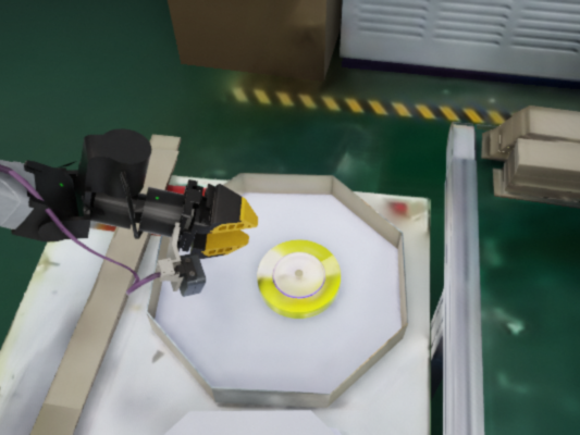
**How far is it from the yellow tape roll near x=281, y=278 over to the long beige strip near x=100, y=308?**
26.1 cm

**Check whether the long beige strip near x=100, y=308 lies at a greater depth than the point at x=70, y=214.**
Yes

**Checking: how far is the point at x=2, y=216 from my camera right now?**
66.6 cm

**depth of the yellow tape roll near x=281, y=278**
89.6 cm

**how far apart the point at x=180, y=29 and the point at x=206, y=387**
164.2 cm

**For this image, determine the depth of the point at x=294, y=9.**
198.6 cm

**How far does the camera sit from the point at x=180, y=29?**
215.3 cm

